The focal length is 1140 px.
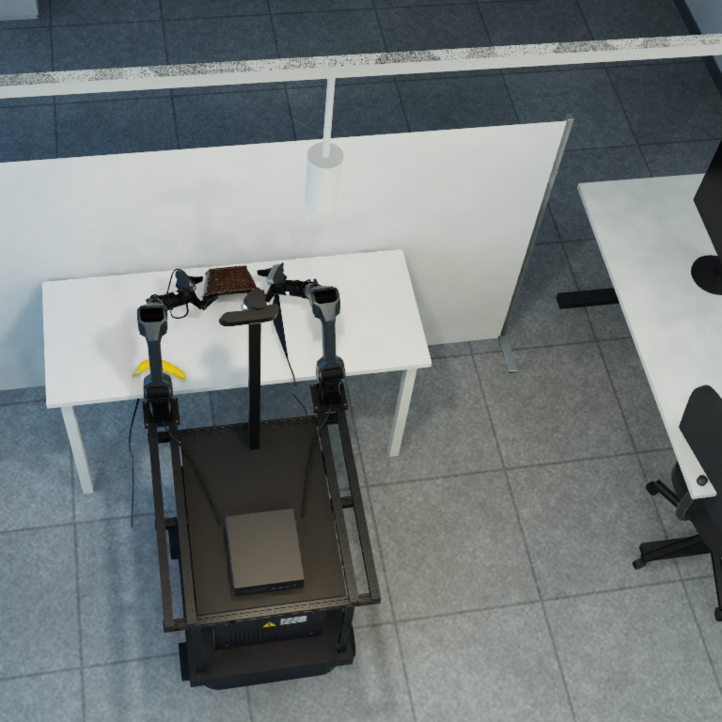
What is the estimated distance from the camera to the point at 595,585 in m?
4.62

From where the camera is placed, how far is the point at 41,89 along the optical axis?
2.19 metres

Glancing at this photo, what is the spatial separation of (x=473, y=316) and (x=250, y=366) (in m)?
1.74

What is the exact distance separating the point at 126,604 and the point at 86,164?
1697 millimetres

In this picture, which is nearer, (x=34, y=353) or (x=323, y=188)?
(x=323, y=188)

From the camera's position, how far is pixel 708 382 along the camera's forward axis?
4334 millimetres

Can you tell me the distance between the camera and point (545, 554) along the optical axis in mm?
4684

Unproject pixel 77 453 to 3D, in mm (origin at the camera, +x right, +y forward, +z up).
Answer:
(-1091, 4398, -356)

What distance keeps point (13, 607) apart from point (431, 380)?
2.00 m

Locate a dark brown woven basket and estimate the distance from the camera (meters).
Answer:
(231, 274), 4.084 meters

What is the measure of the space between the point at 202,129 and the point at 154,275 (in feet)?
5.65

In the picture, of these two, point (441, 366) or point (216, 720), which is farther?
point (441, 366)

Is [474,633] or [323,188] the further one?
[474,633]

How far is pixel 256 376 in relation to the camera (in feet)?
11.94

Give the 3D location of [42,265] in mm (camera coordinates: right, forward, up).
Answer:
(-1194, 4290, 358)

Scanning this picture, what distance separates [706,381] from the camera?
433.5 centimetres

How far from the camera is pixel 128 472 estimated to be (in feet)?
15.56

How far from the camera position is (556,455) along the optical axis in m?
4.95
